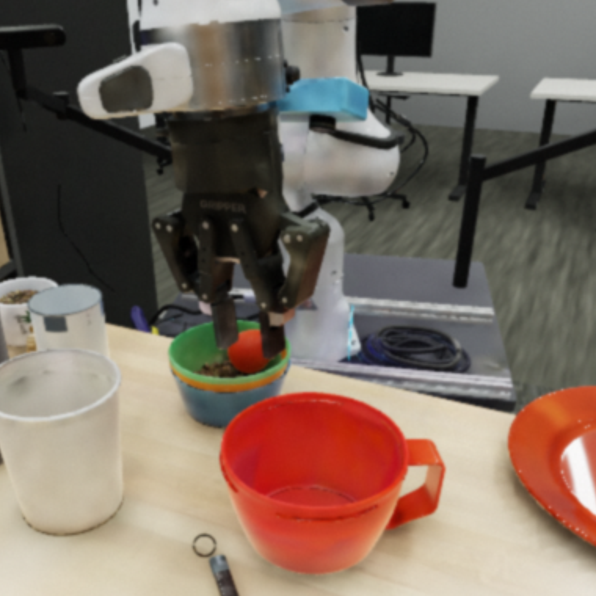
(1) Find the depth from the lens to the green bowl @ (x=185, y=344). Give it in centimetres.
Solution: 69.6cm
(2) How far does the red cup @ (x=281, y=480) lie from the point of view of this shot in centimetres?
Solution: 57.4cm
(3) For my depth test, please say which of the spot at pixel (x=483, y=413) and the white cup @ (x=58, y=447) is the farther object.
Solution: the spot at pixel (x=483, y=413)
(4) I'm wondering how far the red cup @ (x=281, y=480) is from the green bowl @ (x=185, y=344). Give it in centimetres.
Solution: 19.1cm
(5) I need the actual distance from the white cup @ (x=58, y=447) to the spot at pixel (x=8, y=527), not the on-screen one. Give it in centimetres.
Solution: 10.8cm
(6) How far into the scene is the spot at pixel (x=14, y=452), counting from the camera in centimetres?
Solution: 47.9cm
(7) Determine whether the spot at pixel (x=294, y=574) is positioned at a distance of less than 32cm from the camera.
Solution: nope
